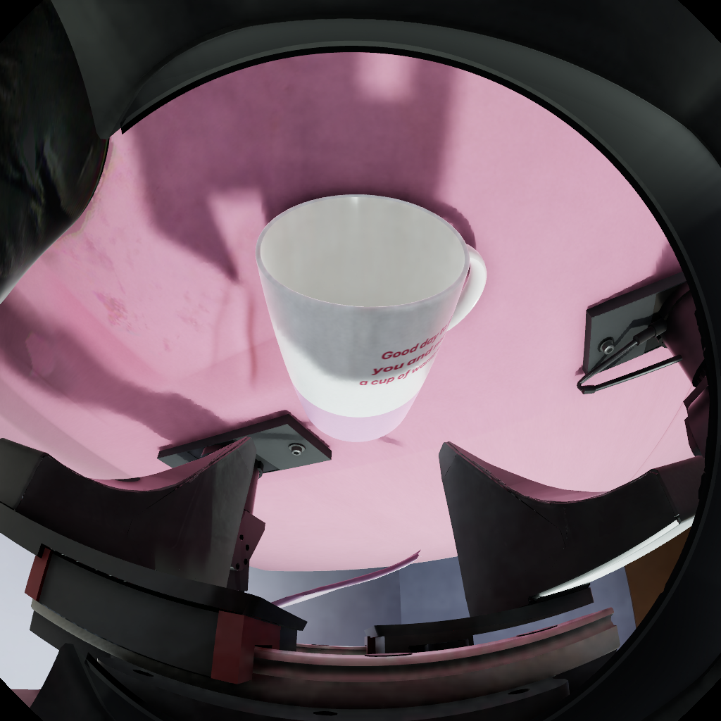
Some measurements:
Distance from camera: which is greater, the point at (361, 388) or the point at (122, 467)?
The point at (122, 467) is further away.
Tell me the distance between the point at (60, 455) and the point at (243, 381).
approx 0.51 m
From the camera, how far is the point at (157, 322)?
The depth is 0.20 m.
Find the distance between the point at (237, 526) and the camera.
Looks like 0.12 m.
